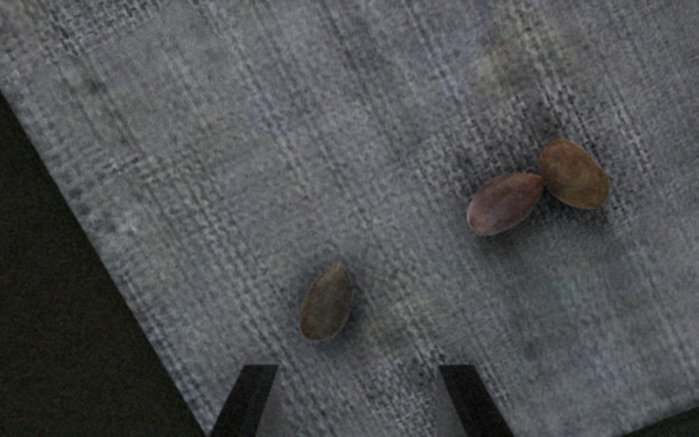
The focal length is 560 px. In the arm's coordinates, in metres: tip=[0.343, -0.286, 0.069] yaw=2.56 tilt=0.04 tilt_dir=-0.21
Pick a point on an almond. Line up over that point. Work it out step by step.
Almond: pixel (320, 299)
Going straight down, the gripper lands at: (360, 371)
Error right in the image ≈ -0.009 m
Error up in the image ≈ 0.021 m
Image right, in the arm's axes = (cos(yaw), sin(yaw)) = (cos(2.56), sin(2.56)) = (-0.836, 0.549)
Image up, in the arm's axes = (-sin(yaw), cos(yaw)) = (-0.549, -0.836)
Move = error right · image right + error up · image up = -0.009 · (-0.836, 0.549) + 0.021 · (-0.549, -0.836) = (-0.004, -0.022) m
Target = tip + move = (0.343, -0.286) + (-0.004, -0.022) = (0.339, -0.308) m
Length of the move = √((-0.004)² + (-0.022)²) = 0.022 m
Lined up before the move (within 0.02 m)? 0.022 ≥ 0.02, so no
